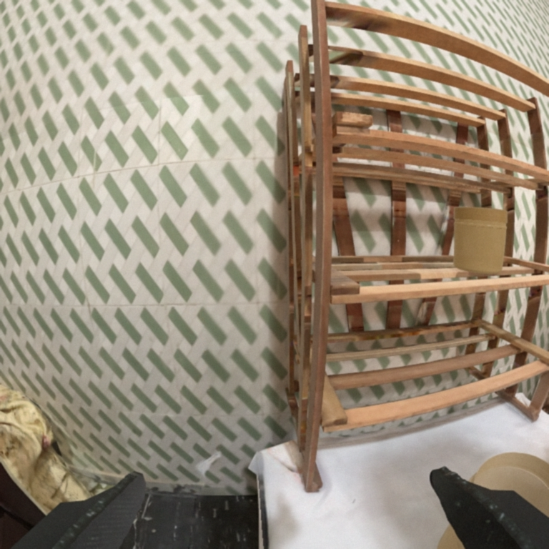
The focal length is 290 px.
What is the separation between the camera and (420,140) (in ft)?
0.872

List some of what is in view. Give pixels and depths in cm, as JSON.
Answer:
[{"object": "wooden shelf rack", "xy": [326, 140], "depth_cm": 26.1}, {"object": "small tan container", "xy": [477, 256], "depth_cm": 38.3}]

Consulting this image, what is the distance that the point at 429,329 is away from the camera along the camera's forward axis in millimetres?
629

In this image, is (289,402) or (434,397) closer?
(434,397)

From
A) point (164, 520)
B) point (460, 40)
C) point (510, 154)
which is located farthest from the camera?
point (164, 520)

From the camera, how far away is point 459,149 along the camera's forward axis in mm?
270

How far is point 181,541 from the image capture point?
539mm

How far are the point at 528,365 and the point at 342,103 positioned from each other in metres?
0.674

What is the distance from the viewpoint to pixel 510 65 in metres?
0.255

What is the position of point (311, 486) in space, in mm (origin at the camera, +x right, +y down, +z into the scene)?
(57, 328, 354)

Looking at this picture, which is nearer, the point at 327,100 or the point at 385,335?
the point at 327,100

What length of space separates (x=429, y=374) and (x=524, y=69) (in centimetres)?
56.4

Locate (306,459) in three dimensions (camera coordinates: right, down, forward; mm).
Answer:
(47, 275, 361)

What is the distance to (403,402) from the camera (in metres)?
0.363

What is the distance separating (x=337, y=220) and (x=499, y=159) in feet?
1.191

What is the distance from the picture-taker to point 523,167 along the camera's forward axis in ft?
0.920

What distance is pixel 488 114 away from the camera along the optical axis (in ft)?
1.532

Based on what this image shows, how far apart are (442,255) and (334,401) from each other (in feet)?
1.563
